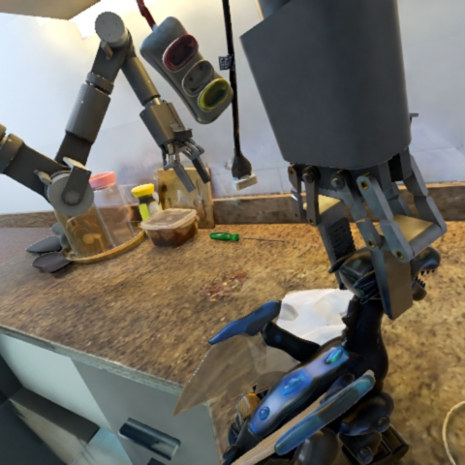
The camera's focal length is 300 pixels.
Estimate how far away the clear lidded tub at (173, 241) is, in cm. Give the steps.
Real span ≈ 12.8 cm
Opposite edges: (152, 241), (197, 228)
Apparent span = √((197 - 152)² + (241 - 228)²) = 47 px
Distance = focal length · real span / apparent span = 300 · 12.8 / 47 = 81.7 cm
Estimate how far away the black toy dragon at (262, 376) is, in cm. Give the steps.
Real span ≈ 16.4 cm
Opposite edges: (182, 391), (387, 353)
Apparent span = √((387 - 182)² + (391 - 353)²) = 208 px
Distance = focal length · real span / apparent span = 300 · 16.4 / 208 = 23.7 cm
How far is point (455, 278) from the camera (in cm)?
45.4
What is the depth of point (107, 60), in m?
0.622
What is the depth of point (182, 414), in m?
0.531
